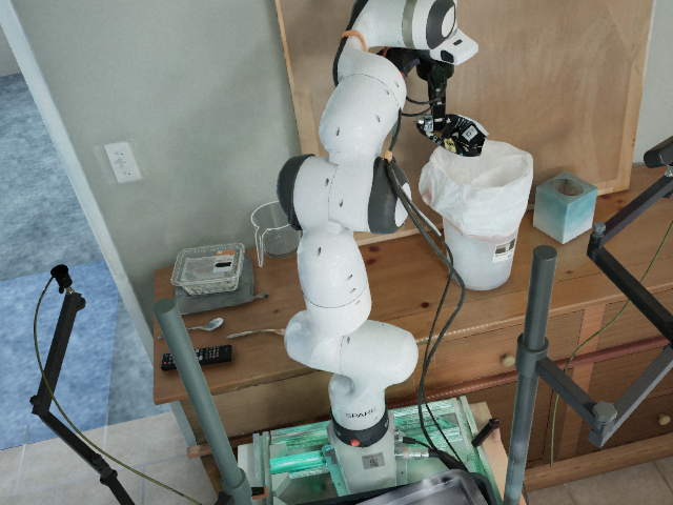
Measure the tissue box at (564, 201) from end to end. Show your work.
Actual span ≈ 19.0 cm
Endpoints: (558, 241), (569, 172)
Apparent span = sqrt((569 - 558)^2 + (241 - 172)^2) = 70 px
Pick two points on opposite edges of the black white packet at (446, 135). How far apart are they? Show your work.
Actual span ≈ 7.9 cm
Endpoints: (442, 148), (456, 113)
Apparent span = sqrt((456 - 442)^2 + (148 - 113)^2) = 38 px
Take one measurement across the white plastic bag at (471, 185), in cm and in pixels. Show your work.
Actual span ≈ 25.0 cm
Endpoints: (420, 175), (527, 197)
Apparent span = sqrt((527 - 420)^2 + (197 - 175)^2) = 109 px
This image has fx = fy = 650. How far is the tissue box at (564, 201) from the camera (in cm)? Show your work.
Depth = focal length * actual span / apparent span = 650 * 19.0 / 70 = 176.4 cm
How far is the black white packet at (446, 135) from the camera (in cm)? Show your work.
Depth = focal length * actual span / apparent span = 650 * 7.9 / 38 = 135.1 cm
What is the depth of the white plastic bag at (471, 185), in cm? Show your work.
Depth = focal length * actual span / apparent span = 650 * 25.0 / 109 = 149.1 cm
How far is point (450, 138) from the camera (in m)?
1.44
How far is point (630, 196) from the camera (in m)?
1.86
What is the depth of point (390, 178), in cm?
95.2
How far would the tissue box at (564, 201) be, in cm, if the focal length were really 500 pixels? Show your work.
Depth = focal length * actual span / apparent span = 500 * 19.0 / 70 = 135.7 cm
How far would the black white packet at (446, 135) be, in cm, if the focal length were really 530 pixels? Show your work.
Depth = focal length * actual span / apparent span = 530 * 7.9 / 38 = 110.2 cm
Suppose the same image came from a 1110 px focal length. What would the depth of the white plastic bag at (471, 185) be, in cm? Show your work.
Depth = focal length * actual span / apparent span = 1110 * 25.0 / 109 = 254.6 cm
